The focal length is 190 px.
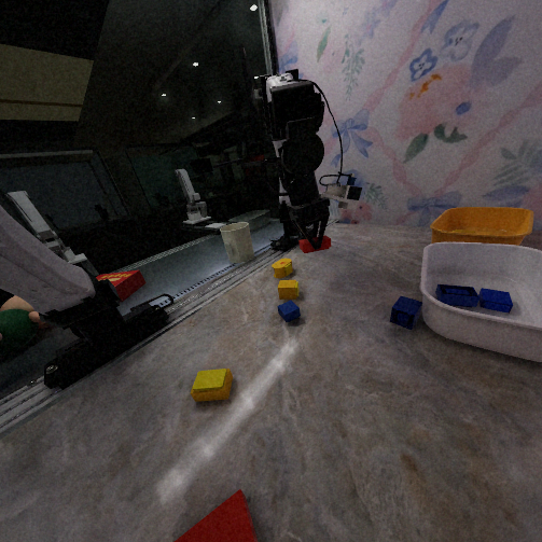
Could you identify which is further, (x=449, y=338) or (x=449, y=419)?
(x=449, y=338)

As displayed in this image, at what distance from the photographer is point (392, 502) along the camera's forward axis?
16.3 centimetres

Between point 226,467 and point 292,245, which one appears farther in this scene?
point 292,245

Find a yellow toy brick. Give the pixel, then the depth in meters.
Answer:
(208,381), 0.262 meters

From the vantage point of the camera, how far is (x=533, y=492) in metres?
0.156

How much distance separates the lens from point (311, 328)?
1.147 ft

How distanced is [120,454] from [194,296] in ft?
1.058

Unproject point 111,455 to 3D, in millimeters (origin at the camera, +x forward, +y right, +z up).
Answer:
(227, -187, -216)

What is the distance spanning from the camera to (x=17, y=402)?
0.314 meters

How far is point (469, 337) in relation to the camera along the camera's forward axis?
0.259m

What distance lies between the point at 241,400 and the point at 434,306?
0.297 m

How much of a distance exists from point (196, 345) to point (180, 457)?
165mm

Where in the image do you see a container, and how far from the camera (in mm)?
(236, 244), 626 mm

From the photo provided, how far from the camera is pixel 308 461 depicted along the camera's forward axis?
19.4 cm

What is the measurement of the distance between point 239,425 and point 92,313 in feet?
0.984

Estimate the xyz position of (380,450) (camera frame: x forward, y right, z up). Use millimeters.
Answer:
(192, 109, -178)

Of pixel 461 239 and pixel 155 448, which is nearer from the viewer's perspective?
pixel 155 448

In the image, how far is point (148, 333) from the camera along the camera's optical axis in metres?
0.409

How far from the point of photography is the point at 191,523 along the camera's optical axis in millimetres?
171

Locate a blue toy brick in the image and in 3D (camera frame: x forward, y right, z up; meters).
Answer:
[407,313], at (0.302, 0.213, -0.065)
